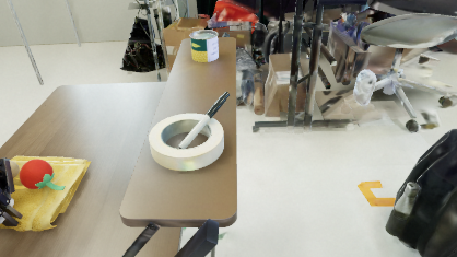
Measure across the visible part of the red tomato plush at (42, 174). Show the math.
Real size ≈ 5.0 cm
Edge pixels: (42, 187), (43, 159)
Apparent size = sqrt((43 - 42)^2 + (187 - 159)^2) = 28 px
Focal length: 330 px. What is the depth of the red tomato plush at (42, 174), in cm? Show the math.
Depth = focal length * real size / apparent size = 330 * 5.0 / 28 = 58.9 cm
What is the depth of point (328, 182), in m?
1.592
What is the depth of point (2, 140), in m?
2.042
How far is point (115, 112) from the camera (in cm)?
86.7
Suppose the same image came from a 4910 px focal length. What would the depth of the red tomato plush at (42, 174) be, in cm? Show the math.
Depth = focal length * real size / apparent size = 4910 * 5.0 / 28 = 876.8 cm
